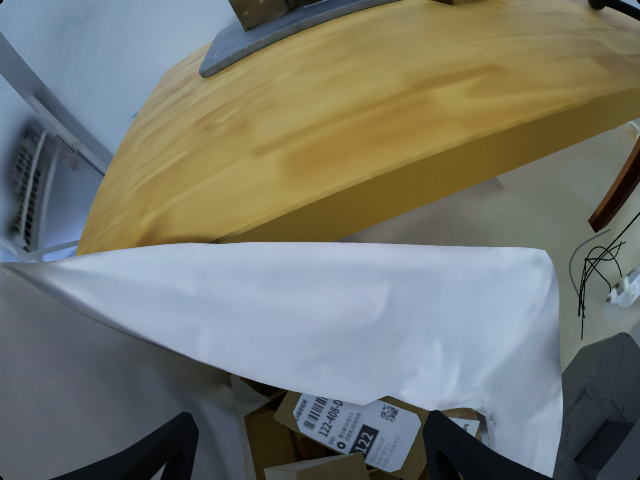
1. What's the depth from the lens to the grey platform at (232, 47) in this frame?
Close to 40cm.
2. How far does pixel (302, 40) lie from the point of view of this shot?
Close to 34cm.
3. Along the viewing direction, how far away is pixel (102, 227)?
Depth: 27cm.
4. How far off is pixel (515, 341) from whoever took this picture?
23cm, roughly.
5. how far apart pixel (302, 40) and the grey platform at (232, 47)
Straight line: 16cm.
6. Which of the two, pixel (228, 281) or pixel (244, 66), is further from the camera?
I'd go with pixel (244, 66).
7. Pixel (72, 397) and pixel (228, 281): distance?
15cm
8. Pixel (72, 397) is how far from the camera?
It's roughly 11cm from the lens.
